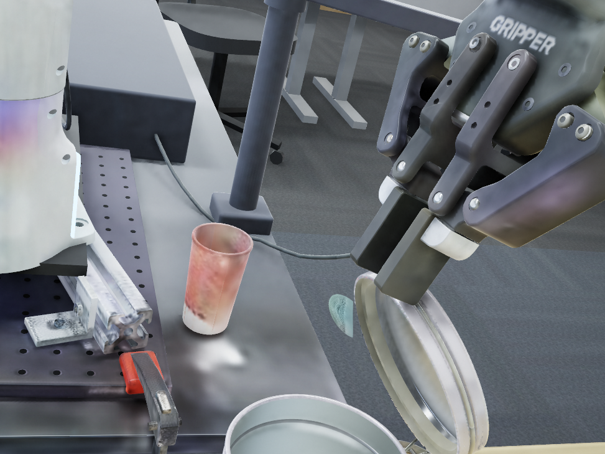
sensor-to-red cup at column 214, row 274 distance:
684 mm
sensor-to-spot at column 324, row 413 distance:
410 mm
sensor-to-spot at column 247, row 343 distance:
726 mm
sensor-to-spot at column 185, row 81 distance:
1049 mm
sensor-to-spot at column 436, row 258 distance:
321 mm
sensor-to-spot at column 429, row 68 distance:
349 mm
